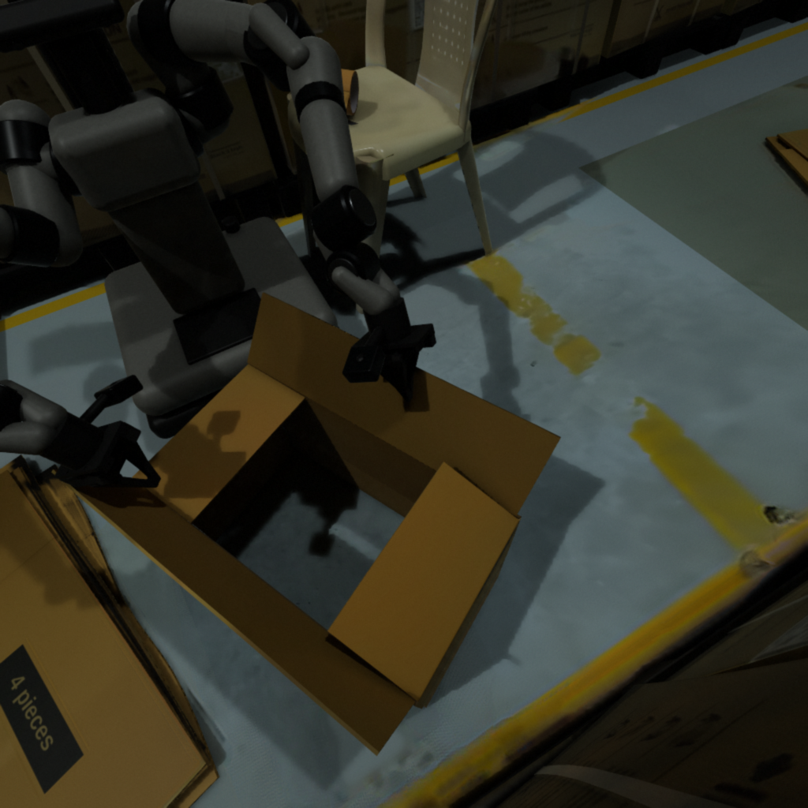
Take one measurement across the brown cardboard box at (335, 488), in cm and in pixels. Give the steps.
True size ≈ 40.5 cm
Edge pixels: (221, 620), (434, 375)
Size in pixels = √((434 − 221)² + (620 − 375)²) = 325 px
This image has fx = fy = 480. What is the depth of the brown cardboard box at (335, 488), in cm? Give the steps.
Distance from the camera = focal length × true size / size in pixels = 480 × 40.5 / 325 = 59.8 cm
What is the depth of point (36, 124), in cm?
75.7
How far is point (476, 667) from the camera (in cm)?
85.4
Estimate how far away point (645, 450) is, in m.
1.061
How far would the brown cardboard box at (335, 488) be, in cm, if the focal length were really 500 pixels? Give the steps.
Distance from the camera = focal length × true size / size in pixels = 500 × 40.5 / 325 = 62.3 cm
